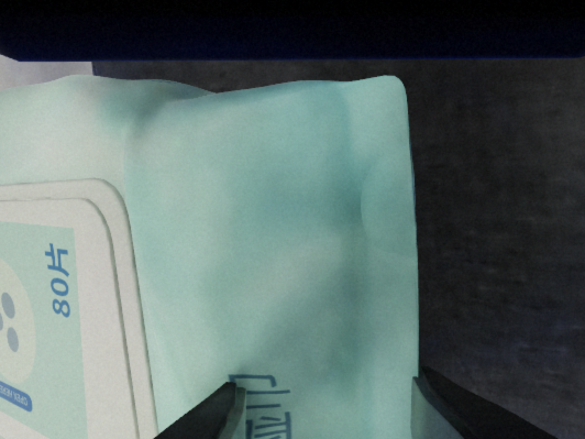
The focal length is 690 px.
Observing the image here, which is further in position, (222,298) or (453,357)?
(453,357)

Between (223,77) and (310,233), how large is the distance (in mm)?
136

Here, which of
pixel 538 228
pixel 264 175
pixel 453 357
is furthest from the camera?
pixel 453 357

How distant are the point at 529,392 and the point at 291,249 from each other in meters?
0.09

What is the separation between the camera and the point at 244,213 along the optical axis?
4.44 inches

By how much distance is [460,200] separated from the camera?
0.590 ft

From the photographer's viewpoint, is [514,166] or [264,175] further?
[514,166]

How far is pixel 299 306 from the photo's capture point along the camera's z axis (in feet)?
0.39

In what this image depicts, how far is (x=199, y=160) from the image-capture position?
4.36 inches

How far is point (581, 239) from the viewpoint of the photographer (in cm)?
15.6

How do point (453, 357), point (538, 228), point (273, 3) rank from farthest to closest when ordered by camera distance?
point (453, 357) → point (538, 228) → point (273, 3)

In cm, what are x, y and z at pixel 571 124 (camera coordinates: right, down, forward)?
(6.2, -2.1, 15.6)

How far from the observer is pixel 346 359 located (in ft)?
0.40

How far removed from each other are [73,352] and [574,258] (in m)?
0.12

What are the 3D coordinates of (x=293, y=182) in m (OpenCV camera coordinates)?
(0.000, -0.006, 0.109)

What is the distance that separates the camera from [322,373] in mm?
123

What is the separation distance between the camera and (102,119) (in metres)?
0.13

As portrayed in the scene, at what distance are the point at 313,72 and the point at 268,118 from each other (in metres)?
0.11

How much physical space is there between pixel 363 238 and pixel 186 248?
0.03m

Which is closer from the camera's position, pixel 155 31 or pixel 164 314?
pixel 155 31

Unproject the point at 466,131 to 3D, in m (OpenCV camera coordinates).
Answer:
(0.044, -0.022, 0.177)

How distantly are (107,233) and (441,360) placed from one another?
9.9 cm

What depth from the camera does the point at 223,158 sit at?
10.9 centimetres
